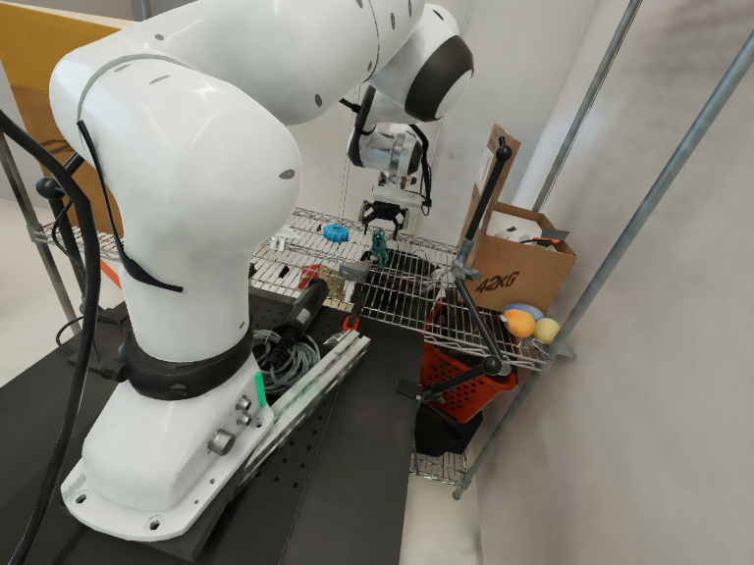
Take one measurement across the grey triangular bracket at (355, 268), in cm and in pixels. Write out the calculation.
True size ≈ 8.4 cm
Endpoints: (339, 264), (368, 272)
Apparent size = √((368 - 339)² + (272 - 264)²) = 30 px
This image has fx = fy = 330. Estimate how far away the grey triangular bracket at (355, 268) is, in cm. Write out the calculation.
Depth = focal length · true size / apparent size = 330 · 8.4 / 30 = 92.4 cm
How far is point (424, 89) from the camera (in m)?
0.40
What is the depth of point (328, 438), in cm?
50.6
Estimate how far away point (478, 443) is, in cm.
131.5
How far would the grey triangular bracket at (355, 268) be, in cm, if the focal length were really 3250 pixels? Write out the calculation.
Depth = focal length · true size / apparent size = 3250 · 8.4 / 30 = 910.0 cm
